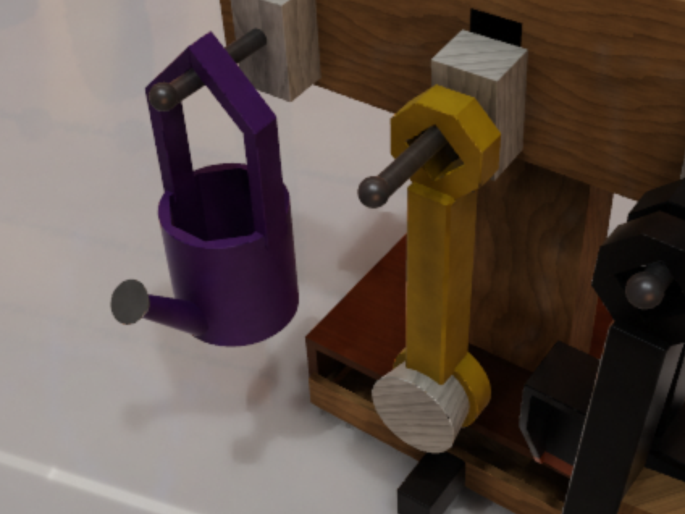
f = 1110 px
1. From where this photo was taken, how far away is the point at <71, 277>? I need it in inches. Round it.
20
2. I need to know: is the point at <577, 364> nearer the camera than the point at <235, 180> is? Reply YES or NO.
YES
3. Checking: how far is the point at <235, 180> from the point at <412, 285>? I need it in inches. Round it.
3
